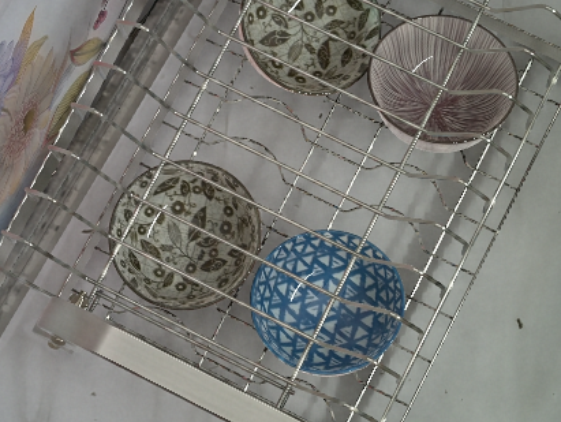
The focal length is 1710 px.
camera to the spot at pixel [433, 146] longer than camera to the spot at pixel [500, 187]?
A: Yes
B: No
A
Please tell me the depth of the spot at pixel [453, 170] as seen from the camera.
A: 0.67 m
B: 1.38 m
B
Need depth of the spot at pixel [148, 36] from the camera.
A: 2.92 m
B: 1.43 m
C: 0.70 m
B
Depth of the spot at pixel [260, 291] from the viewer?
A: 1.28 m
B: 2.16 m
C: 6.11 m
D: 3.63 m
A
